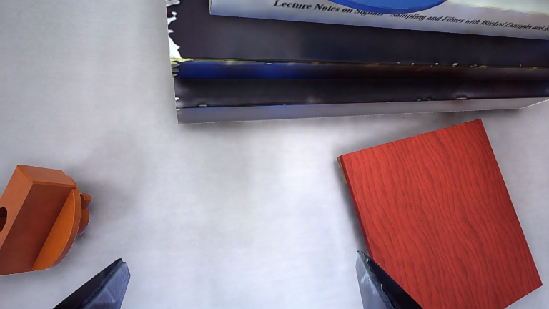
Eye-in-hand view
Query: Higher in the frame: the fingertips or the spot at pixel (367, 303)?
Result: The fingertips
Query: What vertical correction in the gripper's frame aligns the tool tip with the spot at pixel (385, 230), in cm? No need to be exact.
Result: Down 4 centimetres
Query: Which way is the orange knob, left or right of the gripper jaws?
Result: Left
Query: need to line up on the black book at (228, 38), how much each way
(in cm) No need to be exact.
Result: Left 0 centimetres and up 7 centimetres
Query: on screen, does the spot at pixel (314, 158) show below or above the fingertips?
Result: Above
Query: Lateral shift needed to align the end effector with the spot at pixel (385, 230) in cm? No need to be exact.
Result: Right 9 centimetres
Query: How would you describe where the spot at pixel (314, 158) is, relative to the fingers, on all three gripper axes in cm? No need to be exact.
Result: Right 4 centimetres, up 0 centimetres and forward 9 centimetres
